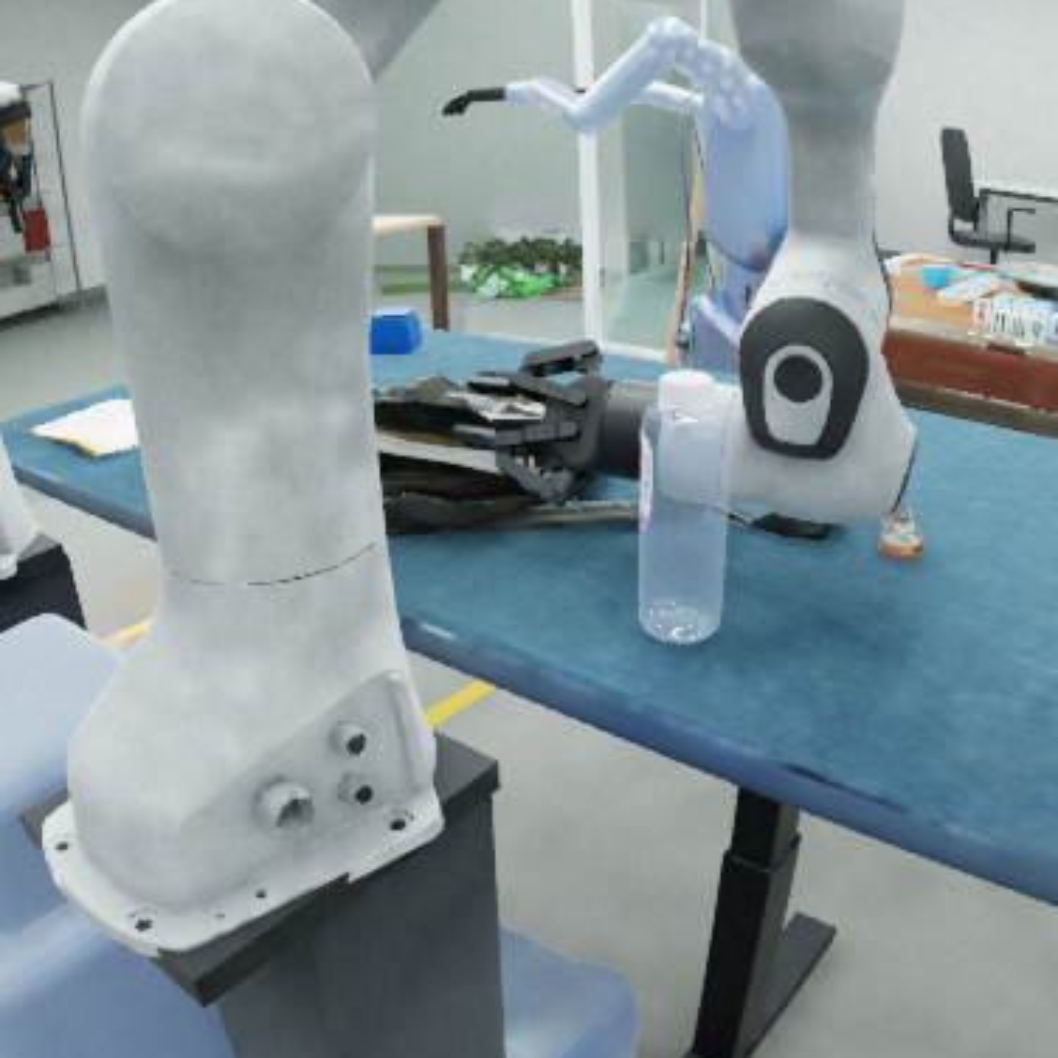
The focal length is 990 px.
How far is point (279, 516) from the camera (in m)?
0.41
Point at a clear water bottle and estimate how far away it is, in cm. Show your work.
Location: (671, 445)
Edge pixels: (638, 522), (725, 525)
Size in pixels = √((725 − 638)² + (525 − 522)²) = 87 px
True size ≈ 5.5 cm
Distance from the camera = focal length × true size / size in pixels = 990 × 5.5 / 87 = 62.6 cm
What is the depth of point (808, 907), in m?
1.41
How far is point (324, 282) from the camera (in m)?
0.35
